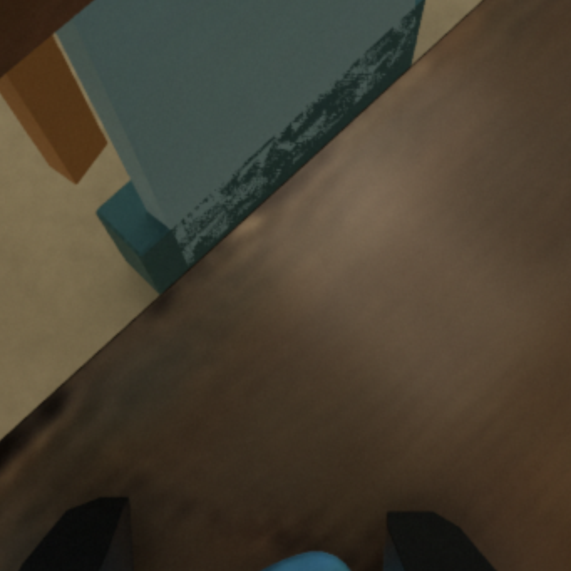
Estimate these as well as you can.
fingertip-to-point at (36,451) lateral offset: 4.9 cm left
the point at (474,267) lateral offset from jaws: 4.9 cm right
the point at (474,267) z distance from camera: 20.4 cm
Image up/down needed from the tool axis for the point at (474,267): up
